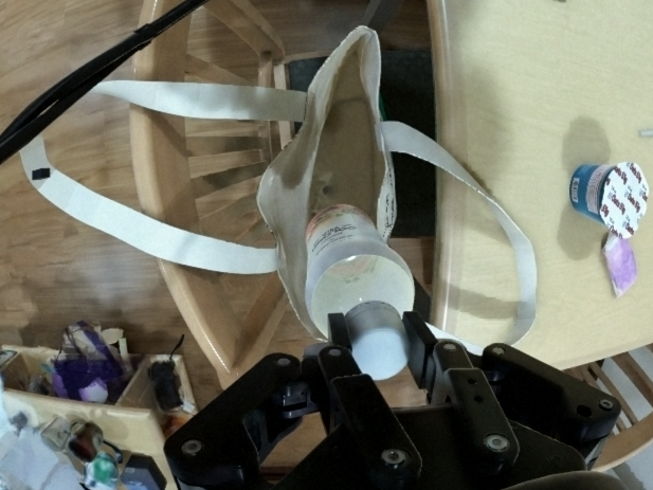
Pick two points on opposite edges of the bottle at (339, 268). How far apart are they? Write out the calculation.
Real span ~ 5.4 cm
Endpoints: (306, 277), (397, 254)
Span in the image = sqrt((397 - 306)**2 + (277 - 254)**2) = 94 px
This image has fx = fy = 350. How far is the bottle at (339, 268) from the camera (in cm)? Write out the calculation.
Depth = focal length * real span / span in the image = 350 * 5.4 / 94 = 20.1 cm
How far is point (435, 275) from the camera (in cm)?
43.6
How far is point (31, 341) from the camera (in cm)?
132.5
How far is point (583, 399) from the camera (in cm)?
8.0
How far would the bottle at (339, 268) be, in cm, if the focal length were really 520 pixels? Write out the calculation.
Depth = focal length * real span / span in the image = 520 * 5.4 / 94 = 29.9 cm
